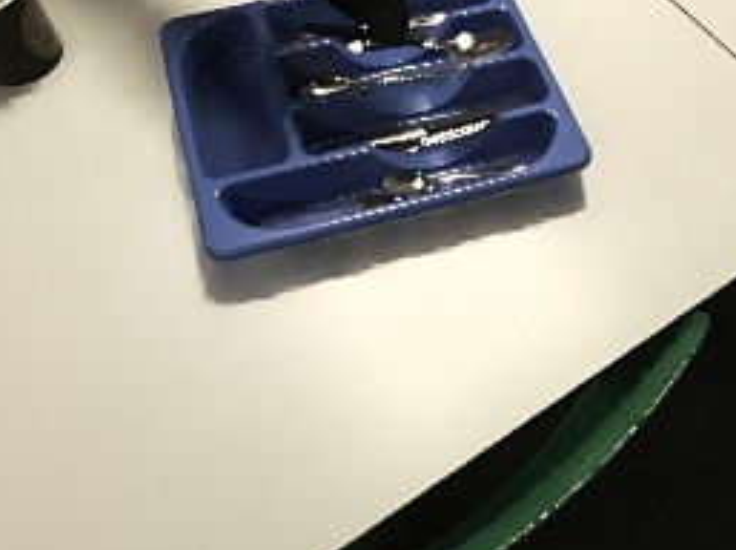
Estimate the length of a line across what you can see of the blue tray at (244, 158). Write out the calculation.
Real span ~ 34.6 cm
Edges: (180, 145), (546, 65)
Apparent span = sqrt((546 - 180)**2 + (145 - 65)**2) = 375 px
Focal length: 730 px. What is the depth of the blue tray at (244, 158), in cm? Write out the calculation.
Distance = focal length * real span / apparent span = 730 * 34.6 / 375 = 67.4 cm
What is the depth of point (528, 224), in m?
0.674
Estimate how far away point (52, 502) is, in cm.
54.9
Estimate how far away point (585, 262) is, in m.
0.658
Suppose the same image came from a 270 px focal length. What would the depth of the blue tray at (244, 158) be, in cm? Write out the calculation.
Distance = focal length * real span / apparent span = 270 * 34.6 / 375 = 24.9 cm
